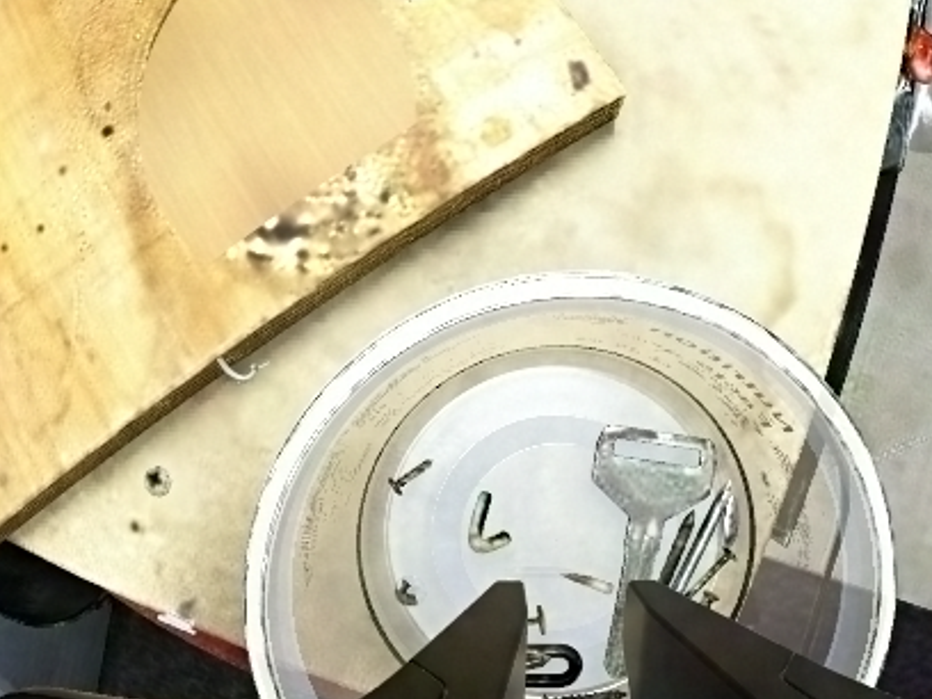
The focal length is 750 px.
<question>How far laterally do the gripper fingers have to travel to be aligned with the wooden board at (193, 213)? Say it as you would aloud.</question>
<answer>Eighty-three millimetres to the left</answer>
<question>What forward advance puts the fingertips level with the wooden board at (193, 213)? Say it as you would aloud.</question>
<answer>Seventy-one millimetres</answer>
